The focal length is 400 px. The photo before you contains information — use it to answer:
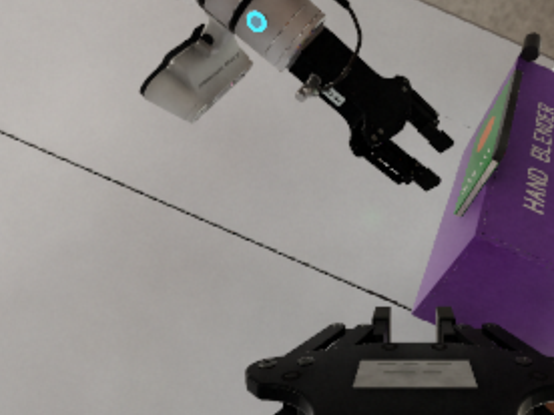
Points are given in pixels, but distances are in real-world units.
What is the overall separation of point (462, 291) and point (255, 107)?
1.814 ft

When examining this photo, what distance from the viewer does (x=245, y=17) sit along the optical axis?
28.7 centimetres

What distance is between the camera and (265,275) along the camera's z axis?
57.8 cm

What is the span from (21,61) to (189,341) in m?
0.538

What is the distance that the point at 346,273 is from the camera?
57.3cm

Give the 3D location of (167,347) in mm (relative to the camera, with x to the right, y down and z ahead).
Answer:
(-101, 156, 540)

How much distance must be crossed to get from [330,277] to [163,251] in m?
0.215

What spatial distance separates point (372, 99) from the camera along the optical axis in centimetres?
30.3

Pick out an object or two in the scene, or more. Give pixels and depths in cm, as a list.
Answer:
- recipe book (502,137): 22.0 cm

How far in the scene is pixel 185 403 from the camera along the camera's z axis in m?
0.508

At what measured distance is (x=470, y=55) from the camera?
2.716 feet

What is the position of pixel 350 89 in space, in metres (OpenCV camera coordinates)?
(0.060, -0.091, 0.297)

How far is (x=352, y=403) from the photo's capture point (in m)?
0.092

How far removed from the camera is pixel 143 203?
2.106ft
